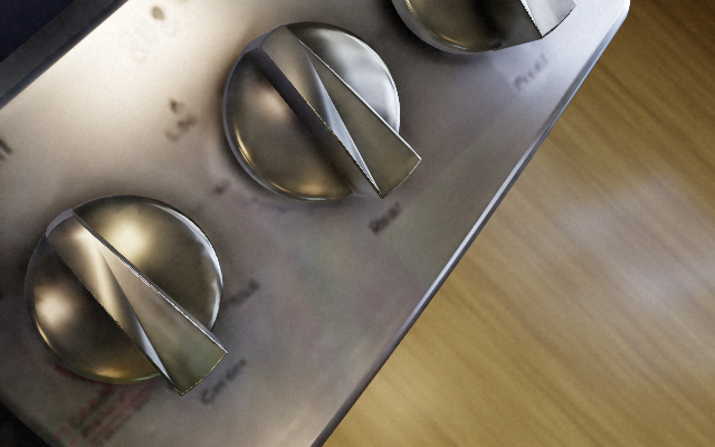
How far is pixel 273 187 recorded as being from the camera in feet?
0.782

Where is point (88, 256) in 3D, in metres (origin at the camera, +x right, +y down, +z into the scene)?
(-0.065, 0.008, 0.205)

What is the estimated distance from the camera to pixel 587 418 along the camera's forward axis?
116.5 cm

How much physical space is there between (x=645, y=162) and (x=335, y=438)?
1.944ft

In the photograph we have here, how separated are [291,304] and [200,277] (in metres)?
0.035

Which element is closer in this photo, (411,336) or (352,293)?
(352,293)

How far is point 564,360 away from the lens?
1.176 m

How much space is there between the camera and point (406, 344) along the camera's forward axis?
1.161m

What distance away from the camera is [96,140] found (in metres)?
0.236

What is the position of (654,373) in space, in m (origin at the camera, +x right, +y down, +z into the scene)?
(0.412, 0.209, 1.184)

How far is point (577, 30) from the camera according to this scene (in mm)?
284

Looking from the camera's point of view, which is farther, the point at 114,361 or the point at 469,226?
the point at 469,226

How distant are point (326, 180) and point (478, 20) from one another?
0.067 m

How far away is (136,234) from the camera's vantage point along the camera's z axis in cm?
22.6

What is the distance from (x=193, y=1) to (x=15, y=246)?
0.275 feet

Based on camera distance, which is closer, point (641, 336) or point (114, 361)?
point (114, 361)

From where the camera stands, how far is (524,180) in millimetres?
1218
